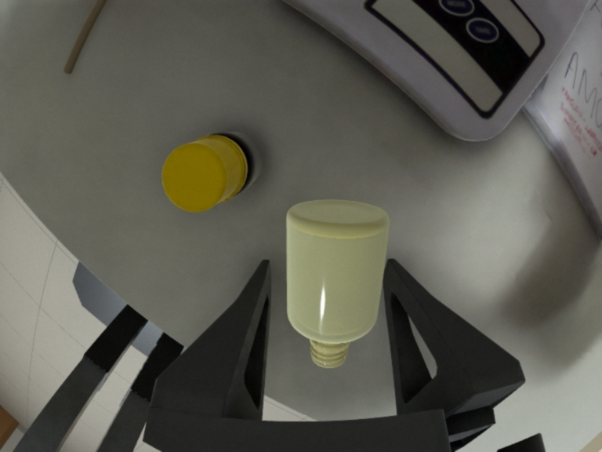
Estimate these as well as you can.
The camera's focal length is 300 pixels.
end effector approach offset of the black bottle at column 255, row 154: 0.4 inches
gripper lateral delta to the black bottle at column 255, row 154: left 1.2 inches
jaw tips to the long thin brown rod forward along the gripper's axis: 2.2 inches
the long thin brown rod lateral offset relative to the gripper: left 4.4 inches
